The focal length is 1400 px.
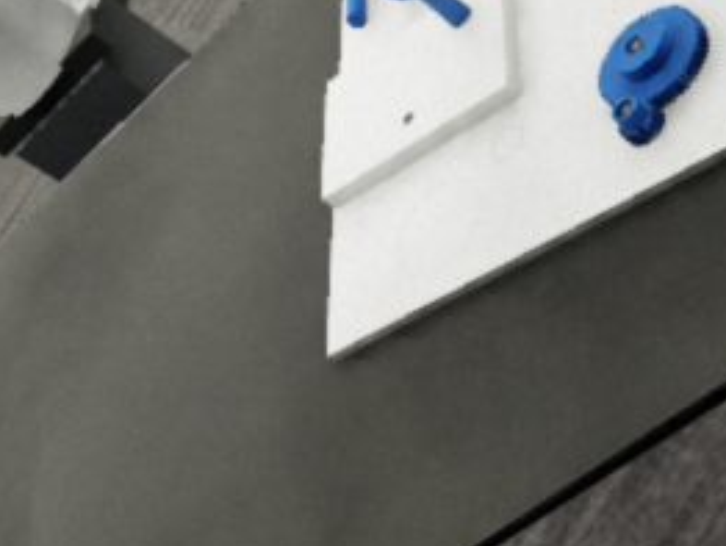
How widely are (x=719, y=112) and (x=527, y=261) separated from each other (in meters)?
0.13

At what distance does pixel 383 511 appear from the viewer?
74.0 centimetres

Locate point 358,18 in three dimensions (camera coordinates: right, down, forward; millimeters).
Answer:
(-3, -179, 972)

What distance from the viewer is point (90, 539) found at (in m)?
0.93

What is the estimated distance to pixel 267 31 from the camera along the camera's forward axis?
3.604 ft

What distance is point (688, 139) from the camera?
69.6cm

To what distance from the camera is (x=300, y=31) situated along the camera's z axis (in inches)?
41.67

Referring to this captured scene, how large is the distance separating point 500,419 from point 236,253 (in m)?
0.32

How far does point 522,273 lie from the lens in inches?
29.52

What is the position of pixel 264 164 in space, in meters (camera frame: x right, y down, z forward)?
(-0.071, -0.078, 1.002)

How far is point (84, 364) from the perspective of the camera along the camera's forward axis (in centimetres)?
105.5

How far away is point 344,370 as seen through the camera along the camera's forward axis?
82.0 centimetres
